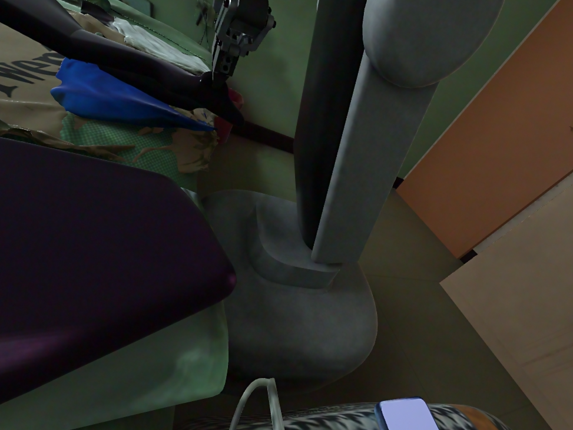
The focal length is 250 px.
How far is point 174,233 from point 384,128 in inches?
12.35

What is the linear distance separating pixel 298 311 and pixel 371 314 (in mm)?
223

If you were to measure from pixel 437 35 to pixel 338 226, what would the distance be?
0.310m

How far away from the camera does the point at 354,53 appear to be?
321 mm

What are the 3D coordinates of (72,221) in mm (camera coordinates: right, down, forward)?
(-170, 5, 197)

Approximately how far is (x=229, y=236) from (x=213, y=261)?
0.382m

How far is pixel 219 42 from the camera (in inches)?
9.05

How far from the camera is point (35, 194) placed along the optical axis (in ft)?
0.663

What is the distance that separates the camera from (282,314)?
1.663 feet

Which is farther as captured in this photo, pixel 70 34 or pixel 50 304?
pixel 70 34

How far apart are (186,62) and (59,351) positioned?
0.896 meters

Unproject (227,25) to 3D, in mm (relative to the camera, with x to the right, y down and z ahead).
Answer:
(-49, -157, 208)

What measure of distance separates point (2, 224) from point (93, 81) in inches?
17.03

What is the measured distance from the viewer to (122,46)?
277 mm

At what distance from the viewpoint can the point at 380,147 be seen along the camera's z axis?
0.382 m

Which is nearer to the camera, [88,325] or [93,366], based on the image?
[88,325]

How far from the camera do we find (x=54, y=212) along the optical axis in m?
0.196

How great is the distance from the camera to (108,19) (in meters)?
0.751

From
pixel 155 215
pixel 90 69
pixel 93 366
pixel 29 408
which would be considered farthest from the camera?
pixel 90 69

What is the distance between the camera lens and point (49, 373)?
135 mm

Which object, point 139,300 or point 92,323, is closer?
point 92,323

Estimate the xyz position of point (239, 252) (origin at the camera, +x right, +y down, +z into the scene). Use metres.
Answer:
(-0.108, 0.087, 0.575)

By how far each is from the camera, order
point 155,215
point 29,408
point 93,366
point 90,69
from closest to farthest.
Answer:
1. point 29,408
2. point 93,366
3. point 155,215
4. point 90,69
